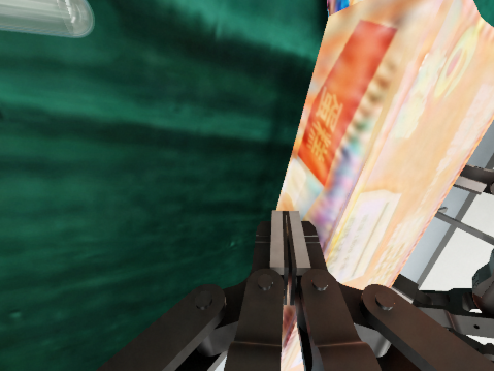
The move that takes the tool tip to the spot at pixel (474, 145), in its own frame, is 10 centimeters to the right, 4 centimeters up and 3 centimeters forward.
Pointing the fingers straight at the glass tube located at (43, 10) calls for a shift of 9 centimeters to the left and 9 centimeters up.
To line the gripper up with the spot at pixel (475, 76), it needs to move 8 centimeters to the right.
In the gripper's forward direction, the gap from the tips to the glass tube located at (43, 10) measures 2 centimeters.
